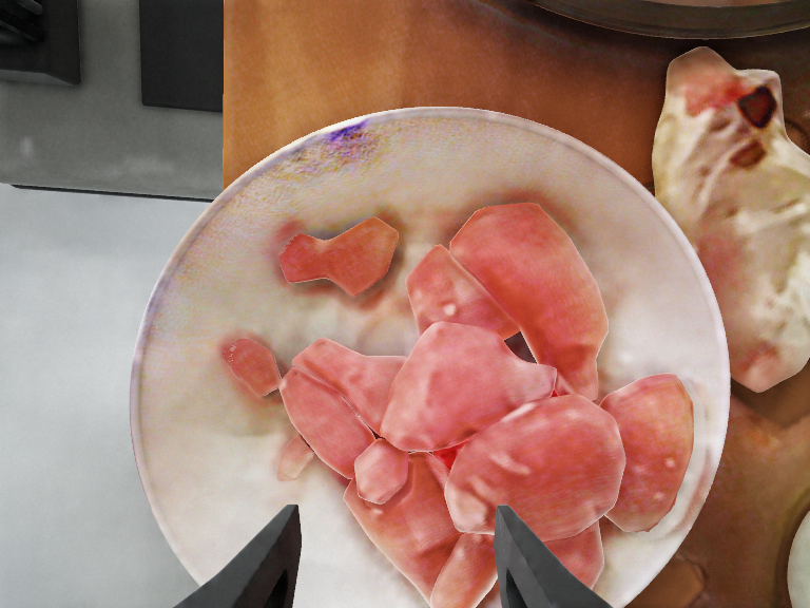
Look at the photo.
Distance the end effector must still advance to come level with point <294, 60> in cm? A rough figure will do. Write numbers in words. nine centimetres
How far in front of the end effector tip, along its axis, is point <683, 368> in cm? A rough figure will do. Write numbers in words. five centimetres
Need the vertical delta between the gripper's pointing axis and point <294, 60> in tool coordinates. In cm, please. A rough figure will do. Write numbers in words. up twelve centimetres
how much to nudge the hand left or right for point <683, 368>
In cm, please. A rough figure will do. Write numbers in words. right ten centimetres
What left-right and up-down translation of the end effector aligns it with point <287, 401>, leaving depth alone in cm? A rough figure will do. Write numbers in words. left four centimetres; up zero centimetres
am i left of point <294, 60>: no
